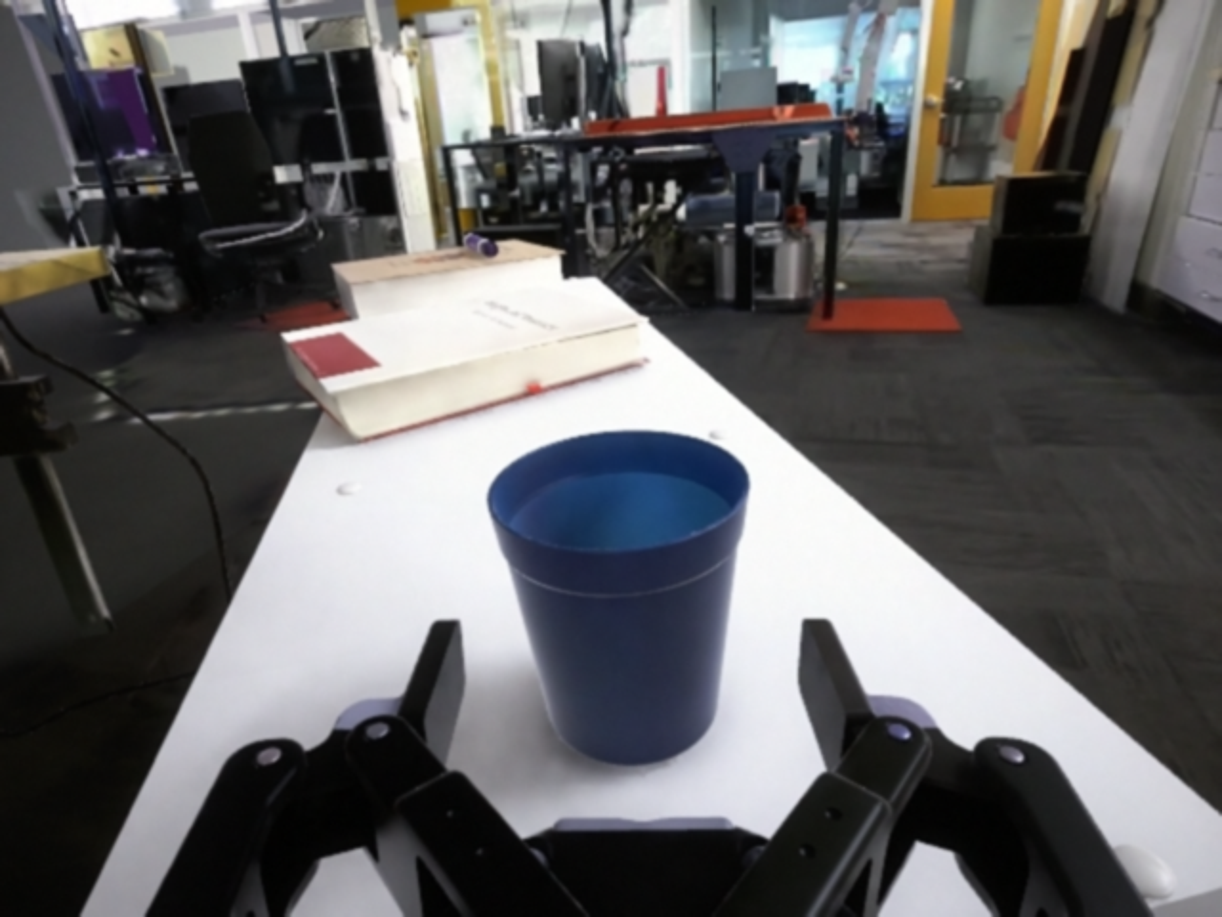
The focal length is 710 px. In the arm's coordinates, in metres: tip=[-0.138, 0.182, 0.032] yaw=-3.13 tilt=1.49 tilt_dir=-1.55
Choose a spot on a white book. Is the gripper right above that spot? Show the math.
White book: at (407, 375)
Going straight down, the gripper lands at: (638, 751)
Offset right in the image ≈ -0.140 m
Offset up in the image ≈ 0.290 m
Image right, in the arm's axes = (cos(yaw), sin(yaw)) = (cos(-3.13), sin(-3.13)) = (-1.000, -0.012)
Image up, in the arm's axes = (-sin(yaw), cos(yaw)) = (0.012, -1.000)
Move = offset right × image right + offset up × image up = -0.140 × (-1.000, -0.012) + 0.290 × (0.012, -1.000) = (0.143, -0.288) m
Goal = tip + move = (-0.138, 0.182) + (0.143, -0.288) = (0.005, -0.106) m
Distance to move = √(0.143² + (-0.288)²) = 0.322 m
Lined up (within 0.02 m)? 0.322 ≥ 0.02, so no
